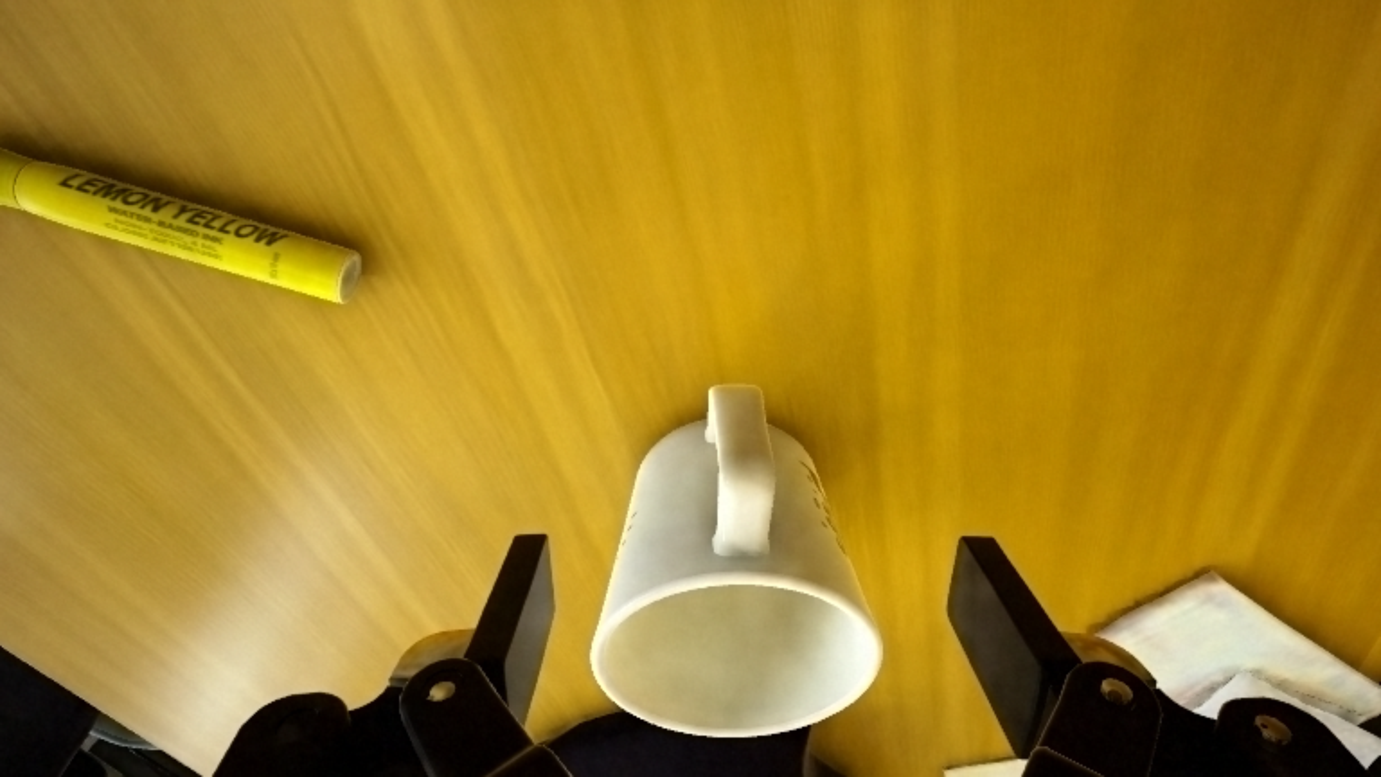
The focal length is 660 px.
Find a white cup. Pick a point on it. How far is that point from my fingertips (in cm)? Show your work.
Where the fingertips would meet: pixel (745, 535), depth ≈ 15.7 cm
White cup: pixel (736, 511), depth ≈ 18.7 cm
Ahead = object depth - fingertip depth = 18.7 - 15.7 = 3.0 cm
Right of the fingertips ≈ 0.0 cm
Down from the fingertips ≈ 0.0 cm
Total distance = √(ahead² + right² + down²) = √(3.0² + 0.0² + 0.0²) = 3.0 cm
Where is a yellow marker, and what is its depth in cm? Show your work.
Location: (106, 202)
Edges: (179, 257), (195, 203)
Span in the image = √((195 - 179)² + (257 - 203)²) = 56 px
Physical span ≈ 1.8 cm
Distance = focal length · physical span / span in the image = 660 · 1.8 / 56 = 21.2 cm
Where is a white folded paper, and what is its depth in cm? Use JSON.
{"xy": [1176, 646], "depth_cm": 35.2}
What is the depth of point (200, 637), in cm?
36.5
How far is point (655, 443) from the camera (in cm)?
28.0
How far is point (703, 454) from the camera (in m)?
0.244
